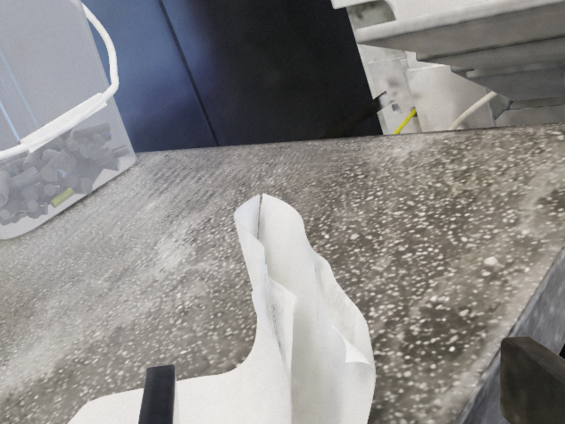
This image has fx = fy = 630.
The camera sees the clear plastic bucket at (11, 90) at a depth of 0.482 metres.
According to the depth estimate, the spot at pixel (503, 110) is 0.742 metres from the camera.
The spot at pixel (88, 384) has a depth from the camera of 0.284 metres.
